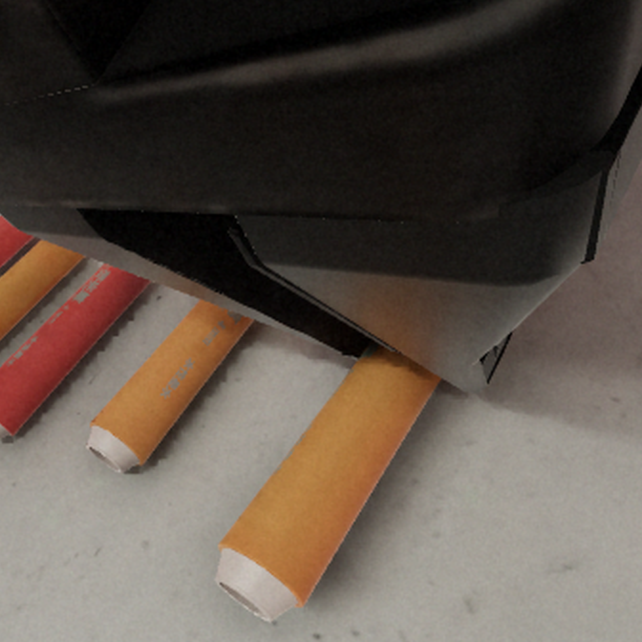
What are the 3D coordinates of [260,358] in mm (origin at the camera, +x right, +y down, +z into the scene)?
(-19, 14, 131)

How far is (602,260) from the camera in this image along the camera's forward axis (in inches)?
5.35

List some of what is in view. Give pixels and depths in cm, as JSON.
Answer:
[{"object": "orange pen", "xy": [356, 446], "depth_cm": 7.8}]

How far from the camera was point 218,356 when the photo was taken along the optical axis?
12.4 cm

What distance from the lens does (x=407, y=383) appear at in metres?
0.089

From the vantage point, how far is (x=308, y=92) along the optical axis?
25 mm

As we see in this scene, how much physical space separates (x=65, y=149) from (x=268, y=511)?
0.054 metres

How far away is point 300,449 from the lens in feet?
0.255

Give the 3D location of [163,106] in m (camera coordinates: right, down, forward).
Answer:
(-0.009, -0.010, 0.029)

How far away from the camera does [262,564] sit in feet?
0.202

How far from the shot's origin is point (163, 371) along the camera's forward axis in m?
0.112

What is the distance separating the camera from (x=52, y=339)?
0.435 ft

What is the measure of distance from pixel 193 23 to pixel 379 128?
11mm
